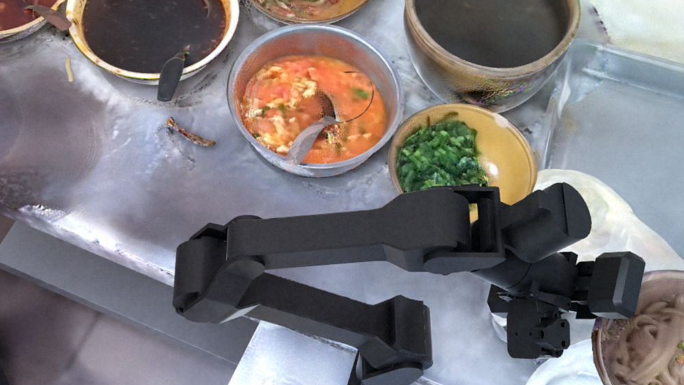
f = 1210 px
I'd like the distance from the camera to the brown curved stick at pixel (189, 137). about 1.60 m
I want to know how far the grey ladle at pixel (309, 138) is from the camera. about 1.54 m
Say the depth of point (395, 245). about 1.11 m
Let me know the depth of point (675, 290). about 1.28 m
Quick one: depth of point (423, 285)? about 1.52 m
Is it more than 3 m from the camera to point (501, 186)? nope
